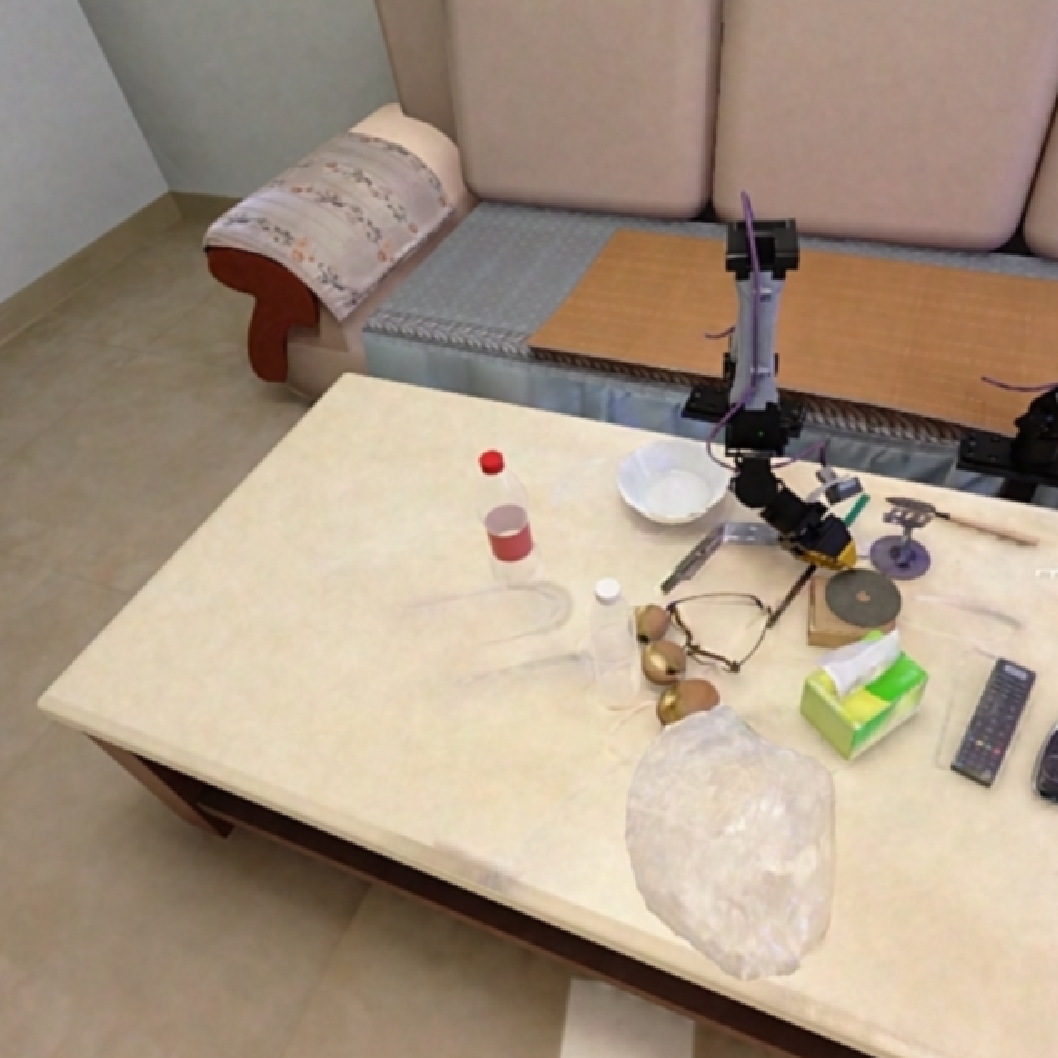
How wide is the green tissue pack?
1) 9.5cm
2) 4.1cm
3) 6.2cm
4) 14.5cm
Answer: 4) 14.5cm
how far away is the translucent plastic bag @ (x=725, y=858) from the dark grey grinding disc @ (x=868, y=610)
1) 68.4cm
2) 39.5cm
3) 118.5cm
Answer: 2) 39.5cm
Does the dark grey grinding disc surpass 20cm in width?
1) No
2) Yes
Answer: 1) No
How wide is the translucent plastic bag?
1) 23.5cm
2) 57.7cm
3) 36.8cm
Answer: 1) 23.5cm
